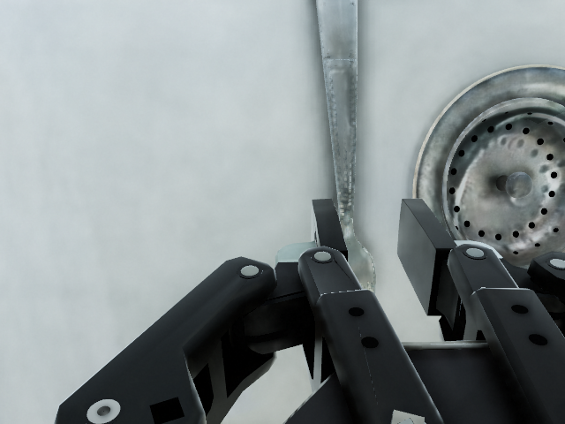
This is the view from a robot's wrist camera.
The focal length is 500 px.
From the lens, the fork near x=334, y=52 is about 8.4 inches away.
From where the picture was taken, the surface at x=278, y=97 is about 8.7 inches away.
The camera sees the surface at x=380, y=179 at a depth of 8.9 inches.
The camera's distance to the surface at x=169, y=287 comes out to 8.6 inches.
